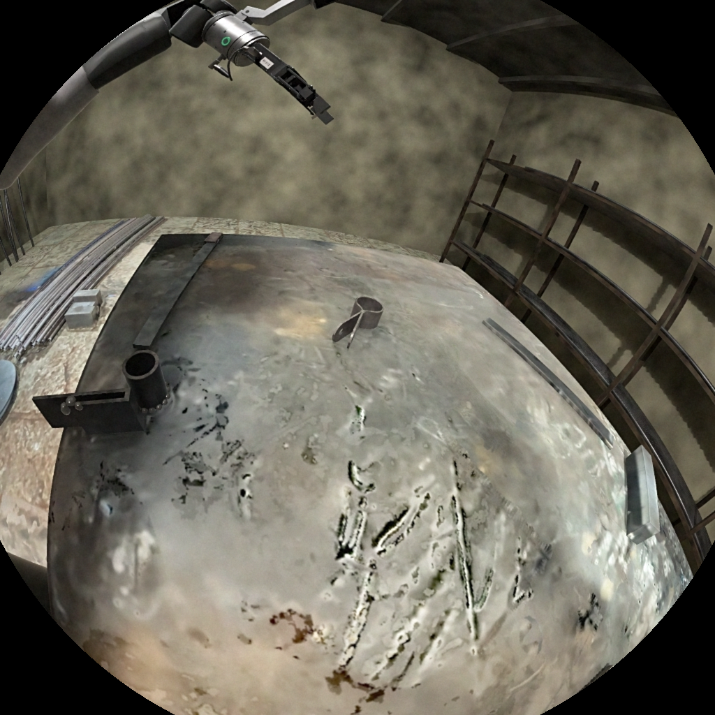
Can you estimate how far the spot at pixel (376, 514) is from the grey steel block seen at (635, 479)?
1) 85.8 cm
2) 41.2 cm
Answer: 2
Can you estimate how far the grey steel ring clamp seen at (363, 306) is from the upright pipe jig seen at (144, 385)?
1) 114.3 cm
2) 26.8 cm
3) 55.4 cm
4) 13.0 cm
Answer: 2
Can you estimate how far the spot at pixel (292, 369) is from the spot at pixel (523, 600)?
1) 28.8 cm
2) 5.4 cm
3) 16.5 cm
4) 9.5 cm
Answer: 1
